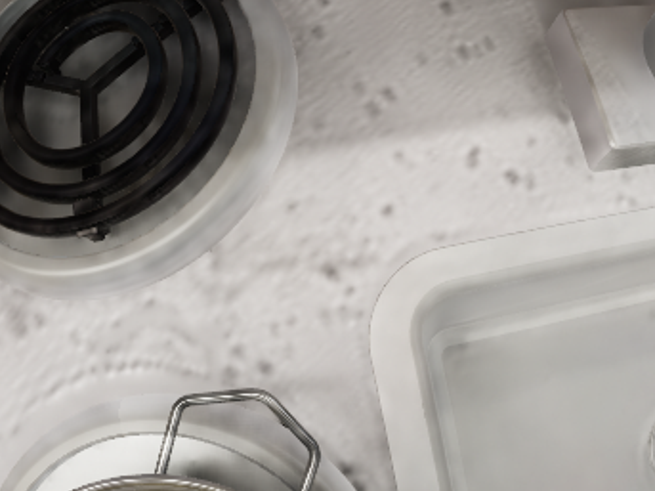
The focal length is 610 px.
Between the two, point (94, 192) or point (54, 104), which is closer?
point (94, 192)

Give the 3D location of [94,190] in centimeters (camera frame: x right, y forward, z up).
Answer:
(-6.8, 17.0, 1.7)

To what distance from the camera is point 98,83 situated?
18.6 cm

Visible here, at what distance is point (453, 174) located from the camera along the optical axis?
7.24 inches

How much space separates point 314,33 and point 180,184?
0.068 meters

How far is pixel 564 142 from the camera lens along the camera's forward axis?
0.606 ft

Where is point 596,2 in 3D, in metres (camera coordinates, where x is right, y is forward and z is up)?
(0.096, 0.197, 0.090)

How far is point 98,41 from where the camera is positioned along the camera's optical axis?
196 mm

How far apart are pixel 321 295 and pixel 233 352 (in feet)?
0.100

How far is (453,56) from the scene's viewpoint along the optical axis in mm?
193

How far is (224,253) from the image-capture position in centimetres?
18.2

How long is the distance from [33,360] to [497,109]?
16.8cm

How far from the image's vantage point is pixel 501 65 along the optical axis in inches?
7.56

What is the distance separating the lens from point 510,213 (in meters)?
0.180

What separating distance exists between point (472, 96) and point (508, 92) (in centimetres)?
1.2

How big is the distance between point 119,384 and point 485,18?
6.64 inches

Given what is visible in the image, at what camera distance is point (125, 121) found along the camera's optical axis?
174 millimetres

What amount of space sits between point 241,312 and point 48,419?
0.234 feet

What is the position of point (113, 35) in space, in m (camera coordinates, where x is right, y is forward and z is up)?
(-0.073, 0.196, 0.074)
